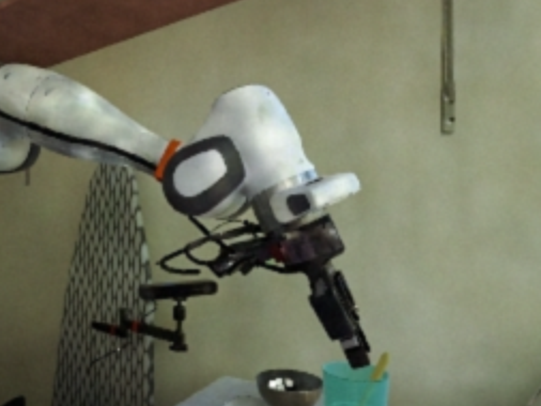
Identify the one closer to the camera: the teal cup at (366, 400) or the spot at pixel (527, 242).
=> the teal cup at (366, 400)
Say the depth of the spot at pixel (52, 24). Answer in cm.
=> roughly 105.2 cm
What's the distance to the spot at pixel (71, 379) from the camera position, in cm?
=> roughly 103.0 cm
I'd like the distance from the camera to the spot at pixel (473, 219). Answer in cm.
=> roughly 83.5 cm
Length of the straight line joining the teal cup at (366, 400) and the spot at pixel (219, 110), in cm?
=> roughly 41.2 cm
